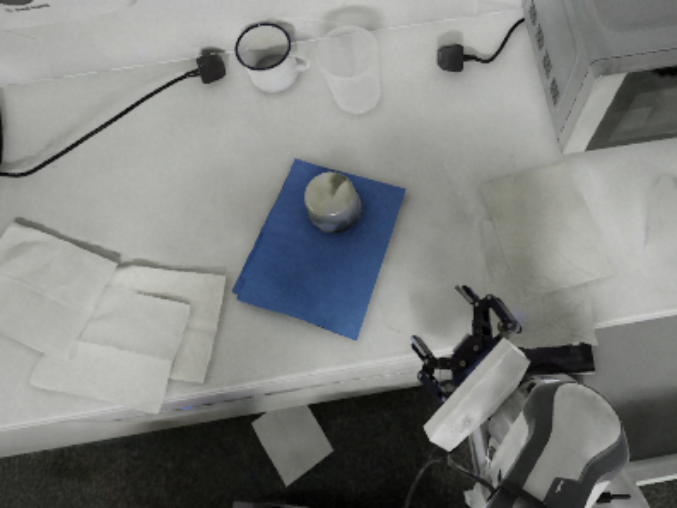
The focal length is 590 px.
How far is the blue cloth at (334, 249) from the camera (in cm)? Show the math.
True size ≈ 19.9 cm
Endpoints: (263, 225), (381, 265)
Size in pixels = √((381 - 263)² + (265 - 225)²) = 125 px
Depth = focal length × true size / size in pixels = 590 × 19.9 / 125 = 93.9 cm
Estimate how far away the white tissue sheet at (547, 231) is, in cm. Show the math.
True size ≈ 19.5 cm
Endpoints: (527, 171), (567, 286)
Size in pixels = √((567 - 527)² + (286 - 171)²) = 122 px
Depth = focal length × true size / size in pixels = 590 × 19.5 / 122 = 94.3 cm
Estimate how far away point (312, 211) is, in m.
0.886
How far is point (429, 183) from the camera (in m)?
0.968
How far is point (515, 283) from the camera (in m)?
0.899
